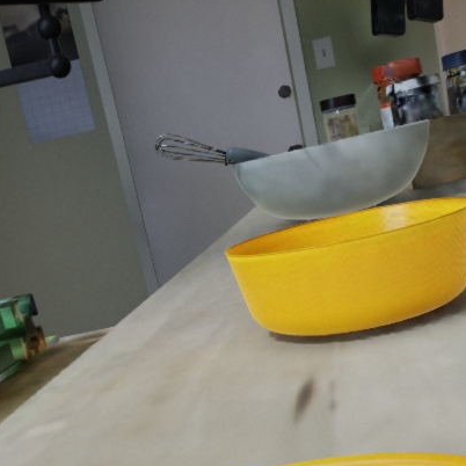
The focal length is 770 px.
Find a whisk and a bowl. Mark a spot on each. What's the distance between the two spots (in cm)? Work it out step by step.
Whisk: at (226, 160), depth ≈ 53.8 cm
Bowl: at (298, 183), depth ≈ 49.6 cm
Difference in the image plane ≈ 5.3 cm
Depth difference = 53.8 - 49.6 = 4.2 cm
Straight-line distance = √(difference in the image plane² + depth difference²) = √(5.3² + 4.2²) = 6.8 cm
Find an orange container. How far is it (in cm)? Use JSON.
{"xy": [348, 255], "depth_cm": 19.8}
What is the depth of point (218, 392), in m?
0.190
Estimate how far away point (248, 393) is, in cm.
18.4
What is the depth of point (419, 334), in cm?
20.1
